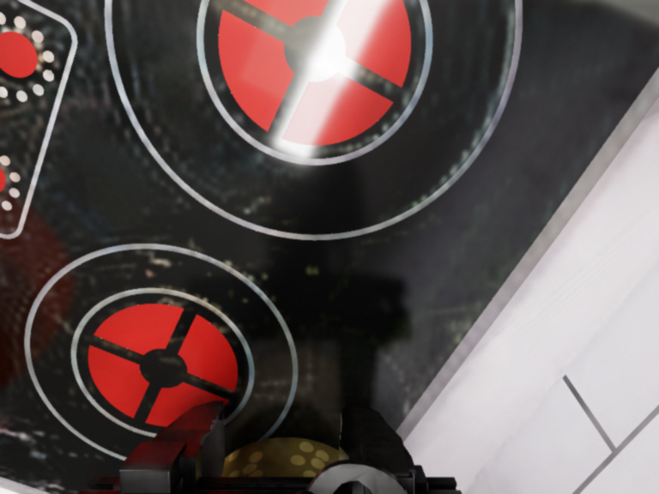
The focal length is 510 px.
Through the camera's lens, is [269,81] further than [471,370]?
No

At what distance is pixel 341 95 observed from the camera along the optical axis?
13.8 cm

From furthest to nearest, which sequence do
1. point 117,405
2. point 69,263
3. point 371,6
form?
point 117,405, point 69,263, point 371,6

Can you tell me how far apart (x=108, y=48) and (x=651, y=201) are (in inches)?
6.39

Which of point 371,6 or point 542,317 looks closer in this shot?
point 371,6

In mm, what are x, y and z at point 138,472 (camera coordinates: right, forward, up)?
(-47, 125, -56)

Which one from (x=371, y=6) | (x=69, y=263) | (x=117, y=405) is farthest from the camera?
(x=117, y=405)

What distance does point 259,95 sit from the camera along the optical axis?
0.451 ft

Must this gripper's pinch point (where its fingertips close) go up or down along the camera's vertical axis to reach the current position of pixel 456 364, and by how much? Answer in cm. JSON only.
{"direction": "up", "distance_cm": 2.6}

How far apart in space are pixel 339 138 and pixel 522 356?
3.98 inches

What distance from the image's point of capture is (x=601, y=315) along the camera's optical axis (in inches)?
6.75

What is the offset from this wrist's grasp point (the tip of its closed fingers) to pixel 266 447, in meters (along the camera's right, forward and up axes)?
(-0.006, 0.001, -0.005)

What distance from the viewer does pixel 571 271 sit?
0.542 ft

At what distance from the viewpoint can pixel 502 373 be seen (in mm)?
181

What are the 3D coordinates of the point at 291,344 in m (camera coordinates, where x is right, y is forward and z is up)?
(-0.013, 0.168, -0.032)

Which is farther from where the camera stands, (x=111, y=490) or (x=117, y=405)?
(x=117, y=405)

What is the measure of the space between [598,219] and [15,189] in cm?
17.5

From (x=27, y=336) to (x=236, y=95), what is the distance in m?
0.106

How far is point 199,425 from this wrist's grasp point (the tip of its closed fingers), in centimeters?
3.5

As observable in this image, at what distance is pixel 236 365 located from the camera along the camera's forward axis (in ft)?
0.563

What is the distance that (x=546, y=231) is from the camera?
0.153 meters

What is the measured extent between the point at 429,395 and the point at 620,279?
0.242ft

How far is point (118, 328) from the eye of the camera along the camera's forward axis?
6.53 inches

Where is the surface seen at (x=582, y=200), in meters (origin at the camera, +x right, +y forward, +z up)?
(0.074, 0.149, 0.014)

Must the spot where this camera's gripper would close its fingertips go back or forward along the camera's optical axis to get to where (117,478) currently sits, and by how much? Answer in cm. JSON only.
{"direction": "back", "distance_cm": 3.9}

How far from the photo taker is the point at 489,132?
0.141m

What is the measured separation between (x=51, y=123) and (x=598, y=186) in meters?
0.160
